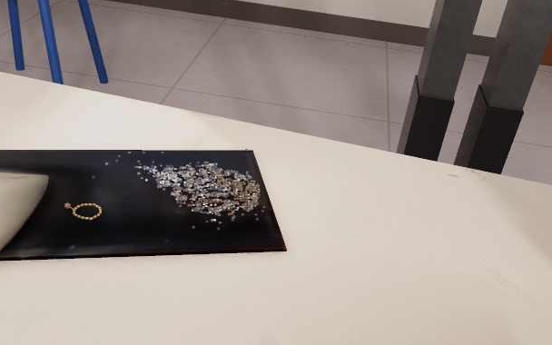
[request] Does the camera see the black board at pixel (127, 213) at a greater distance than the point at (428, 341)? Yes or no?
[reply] yes
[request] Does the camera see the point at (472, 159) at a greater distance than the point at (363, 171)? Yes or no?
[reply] yes
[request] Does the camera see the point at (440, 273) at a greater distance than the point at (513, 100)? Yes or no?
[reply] no
